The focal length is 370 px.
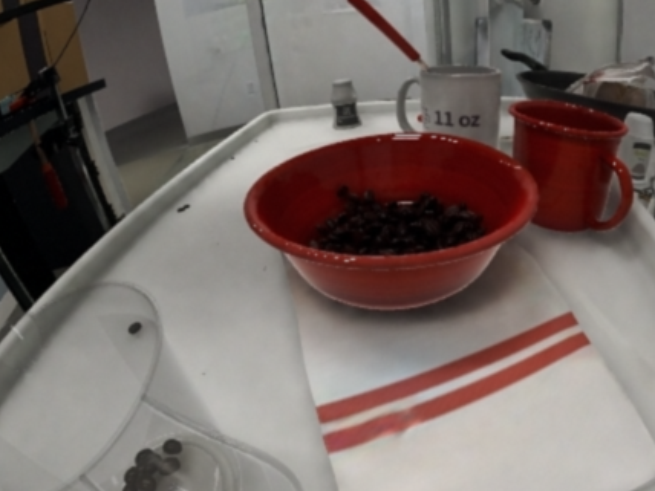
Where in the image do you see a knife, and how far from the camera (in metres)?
(377,19), 0.275 metres

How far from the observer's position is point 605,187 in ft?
0.66

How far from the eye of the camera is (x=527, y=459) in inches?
4.22

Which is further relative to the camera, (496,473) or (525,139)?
(525,139)

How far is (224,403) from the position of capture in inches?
6.43

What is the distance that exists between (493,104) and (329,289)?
0.24 m

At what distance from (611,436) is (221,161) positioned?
0.48m

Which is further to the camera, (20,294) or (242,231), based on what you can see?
(20,294)

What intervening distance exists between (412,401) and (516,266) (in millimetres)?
111

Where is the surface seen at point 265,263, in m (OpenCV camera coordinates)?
(-0.044, 0.013, 0.257)

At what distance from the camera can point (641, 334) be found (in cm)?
14.0

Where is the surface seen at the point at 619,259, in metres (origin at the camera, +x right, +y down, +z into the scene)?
(0.193, 0.008, 0.192)

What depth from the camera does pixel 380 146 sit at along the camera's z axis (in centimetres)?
26.7

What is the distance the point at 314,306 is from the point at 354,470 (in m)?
0.10

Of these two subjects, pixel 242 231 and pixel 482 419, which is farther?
pixel 242 231

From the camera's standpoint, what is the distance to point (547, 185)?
0.21m

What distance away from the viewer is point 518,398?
131 millimetres

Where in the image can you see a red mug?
(583,175)

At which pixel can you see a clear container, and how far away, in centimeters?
(153, 485), 6.1 centimeters

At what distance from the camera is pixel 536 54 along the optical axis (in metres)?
1.03
